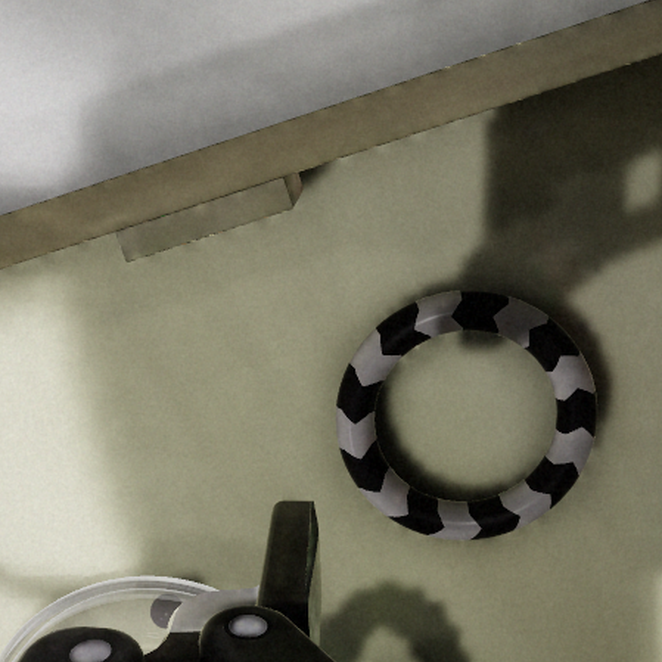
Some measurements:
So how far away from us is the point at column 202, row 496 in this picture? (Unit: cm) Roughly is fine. 22 cm
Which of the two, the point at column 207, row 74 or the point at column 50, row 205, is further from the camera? the point at column 207, row 74
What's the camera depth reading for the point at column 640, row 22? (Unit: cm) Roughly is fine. 14 cm
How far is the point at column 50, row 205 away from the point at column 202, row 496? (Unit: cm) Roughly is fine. 9 cm
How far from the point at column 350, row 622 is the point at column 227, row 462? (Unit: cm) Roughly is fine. 5 cm
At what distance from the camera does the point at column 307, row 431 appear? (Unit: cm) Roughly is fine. 21 cm
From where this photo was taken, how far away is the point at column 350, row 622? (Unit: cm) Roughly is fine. 22 cm
